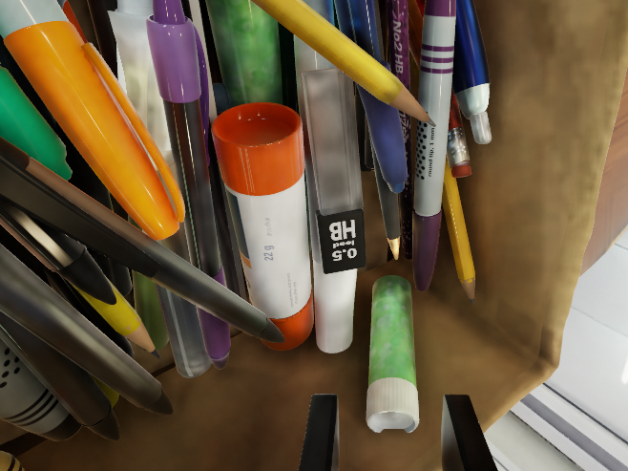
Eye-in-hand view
Query: In the direction the fingers point, how far is the lead case at (337, 101) ahead of the jaws? No need to be exact.
Result: About 2 centimeters, forward only.
Query: How far does the hand have to reach forward to get level with the green cylinder at (388, 400)? No need to be exact.
Result: 2 centimeters.
Query: Figure out if the end effector must move up or down in its own image frame to point at the lead case at (337, 101).
Result: Shift up, then it points at the lead case at (337, 101).
Query: Along the approach axis only, how far from the fingertips to pixel (601, 93)? No need to be exact.
Result: 3 centimeters.
Query: sideways + vertical offset from gripper axis to the yellow pencil at (326, 35)
No need to be exact.
Result: 2 centimeters left and 10 centimeters up, then it's aligned.
Query: how far to pixel (441, 249) from the fingertips
No need to be exact.
Result: Approximately 10 centimeters.
